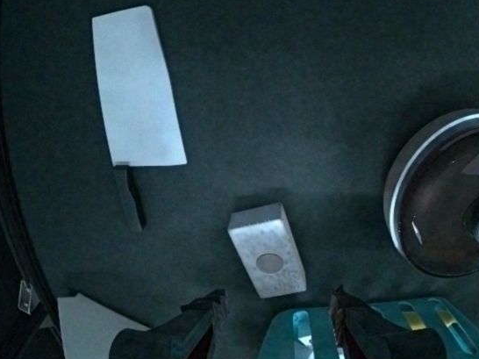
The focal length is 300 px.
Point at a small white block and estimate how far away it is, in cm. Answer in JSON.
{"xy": [247, 228], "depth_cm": 18.5}
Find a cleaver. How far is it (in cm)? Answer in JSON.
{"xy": [140, 70], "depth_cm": 16.4}
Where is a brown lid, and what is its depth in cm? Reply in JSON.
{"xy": [450, 236], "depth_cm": 16.3}
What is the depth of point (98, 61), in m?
0.159
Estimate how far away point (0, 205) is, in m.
0.188
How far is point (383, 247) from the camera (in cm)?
21.9
